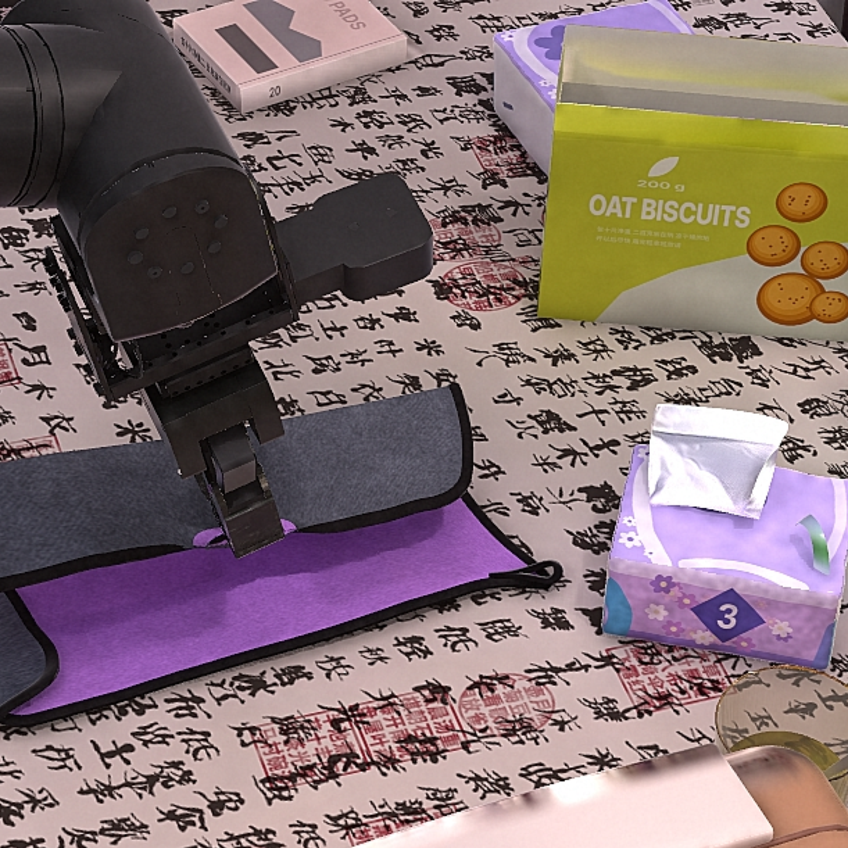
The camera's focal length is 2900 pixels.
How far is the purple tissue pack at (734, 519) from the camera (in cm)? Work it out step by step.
True size ≈ 13.1 cm
Edges: (712, 650), (752, 413)
Size in pixels = √((752 - 712)² + (650 - 413)²) = 240 px
Depth = focal length × true size / size in pixels = 2900 × 13.1 / 240 = 158.3 cm
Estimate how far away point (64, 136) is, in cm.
118.0
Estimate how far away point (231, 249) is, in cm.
122.0
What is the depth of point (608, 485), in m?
1.682
